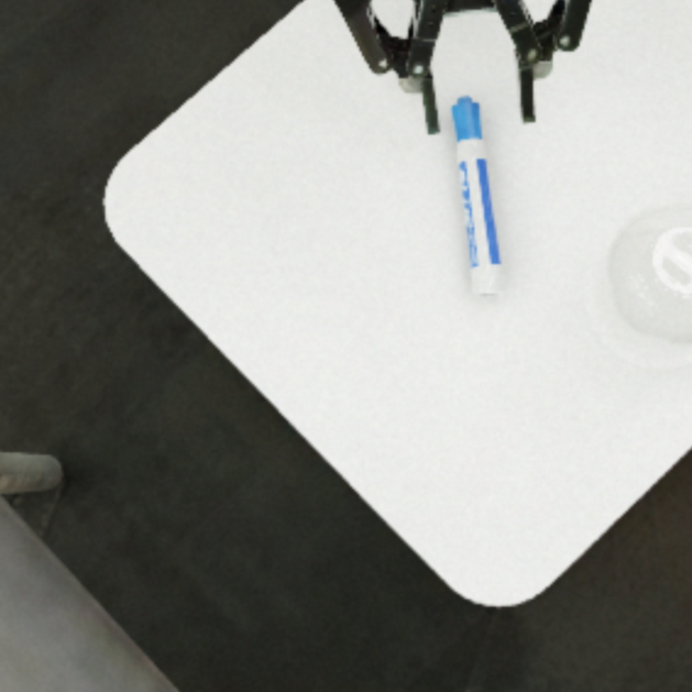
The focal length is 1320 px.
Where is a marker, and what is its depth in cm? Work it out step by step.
Position in the image: (468, 157)
Endpoints: (471, 139), (489, 295)
Span in pixels = sqrt((489 - 471)**2 + (295 - 139)**2) = 157 px
Real span ~ 9.4 cm
Distance = focal length * real span / span in pixels = 1320 * 9.4 / 157 = 79.0 cm
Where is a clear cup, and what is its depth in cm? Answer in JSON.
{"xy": [641, 309], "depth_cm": 67.0}
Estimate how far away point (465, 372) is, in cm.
77.0
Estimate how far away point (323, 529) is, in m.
1.37
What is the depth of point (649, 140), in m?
0.80
